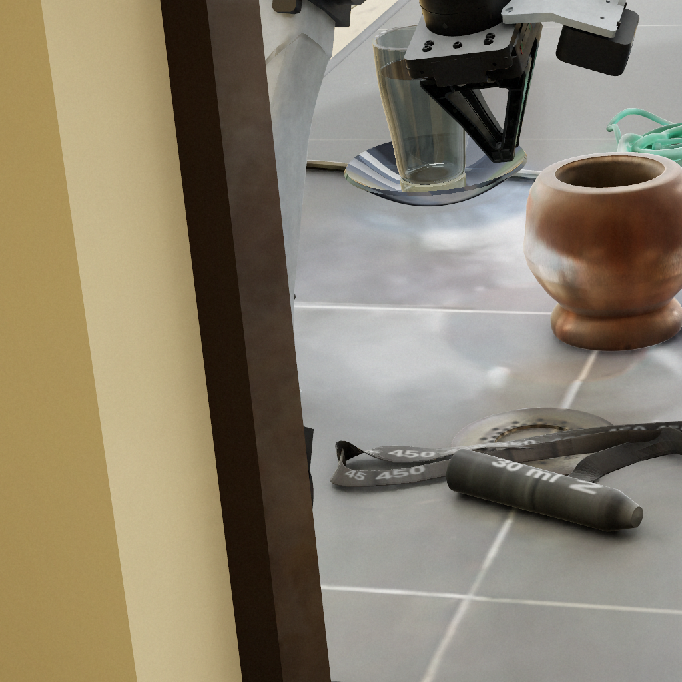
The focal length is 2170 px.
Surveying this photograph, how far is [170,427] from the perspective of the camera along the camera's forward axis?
0.580 m

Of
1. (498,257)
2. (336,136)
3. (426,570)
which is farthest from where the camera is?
(336,136)

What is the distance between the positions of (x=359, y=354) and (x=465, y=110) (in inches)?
7.85

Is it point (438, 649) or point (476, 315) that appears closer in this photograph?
point (438, 649)

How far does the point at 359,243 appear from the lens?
166.3 cm

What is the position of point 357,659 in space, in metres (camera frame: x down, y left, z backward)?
(0.158, -0.008, -1.074)

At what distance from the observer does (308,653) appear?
663 mm

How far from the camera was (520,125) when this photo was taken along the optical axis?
4.463 feet

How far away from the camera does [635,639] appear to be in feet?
3.505

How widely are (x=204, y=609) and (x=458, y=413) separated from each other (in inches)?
29.37

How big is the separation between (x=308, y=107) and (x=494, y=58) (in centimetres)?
27.8

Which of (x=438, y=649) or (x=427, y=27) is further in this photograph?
(x=427, y=27)

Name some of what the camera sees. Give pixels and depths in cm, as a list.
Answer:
- brown pot (599, 252): 137.5 cm
- dark grey cylinder (473, 475): 121.7 cm

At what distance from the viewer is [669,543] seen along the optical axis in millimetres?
1159

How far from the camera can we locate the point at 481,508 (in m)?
1.218

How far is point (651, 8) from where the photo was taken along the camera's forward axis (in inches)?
90.05

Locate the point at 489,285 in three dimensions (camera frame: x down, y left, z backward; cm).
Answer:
(-4.0, -10.6, -155.2)

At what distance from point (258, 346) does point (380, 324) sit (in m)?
0.890
